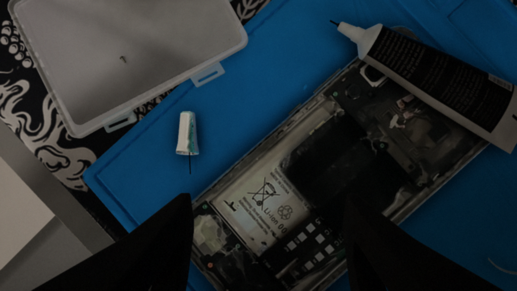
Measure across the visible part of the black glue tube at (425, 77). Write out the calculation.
True span ≈ 2.4 cm
Endpoints: (415, 95), (441, 50)
Span in pixels = sqrt((441 - 415)^2 + (95 - 50)^2) = 52 px
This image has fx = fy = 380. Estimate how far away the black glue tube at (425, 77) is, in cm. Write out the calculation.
Distance = focal length * true span / span in pixels = 380 * 2.4 / 52 = 17.5 cm
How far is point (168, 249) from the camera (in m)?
0.093
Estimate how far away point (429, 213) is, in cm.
19.8
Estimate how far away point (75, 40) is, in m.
0.207
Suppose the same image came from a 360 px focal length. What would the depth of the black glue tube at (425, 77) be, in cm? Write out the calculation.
Distance = focal length * true span / span in pixels = 360 * 2.4 / 52 = 16.6 cm
